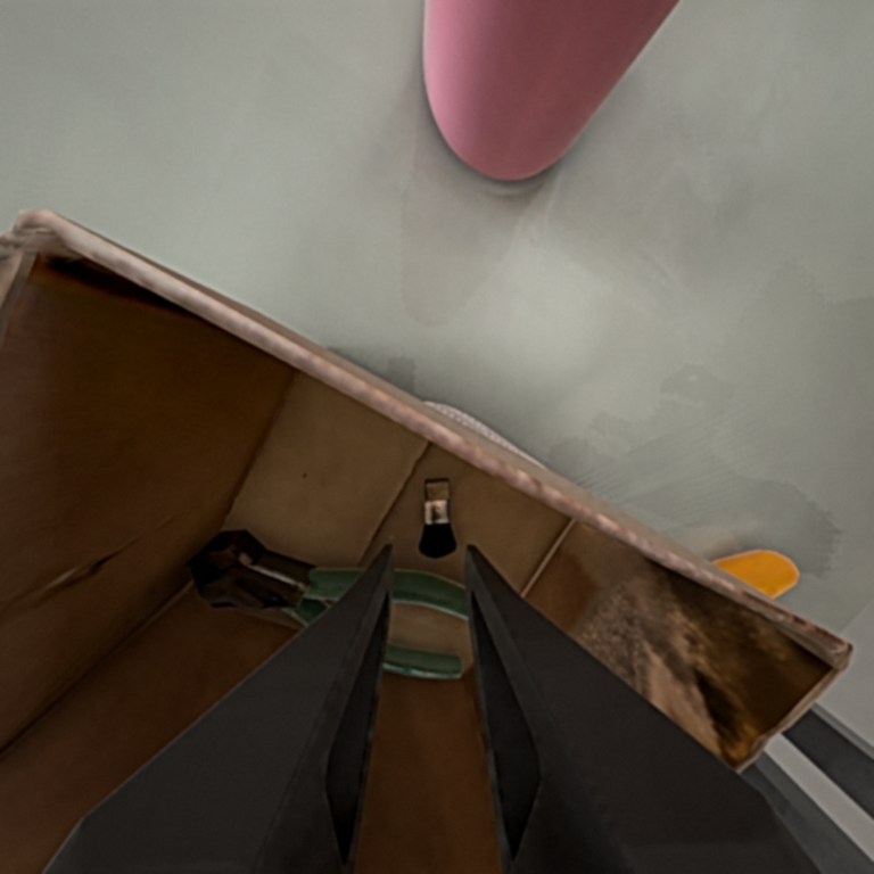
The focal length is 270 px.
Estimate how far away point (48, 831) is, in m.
0.07
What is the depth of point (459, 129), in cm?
9.7
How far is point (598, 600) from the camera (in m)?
0.11
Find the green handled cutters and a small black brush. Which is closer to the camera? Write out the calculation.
Green handled cutters: at (252, 565), depth ≈ 10.9 cm
Small black brush: at (438, 519), depth ≈ 13.0 cm
Compare the depths: 10.9 < 13.0
Closer to the camera: green handled cutters
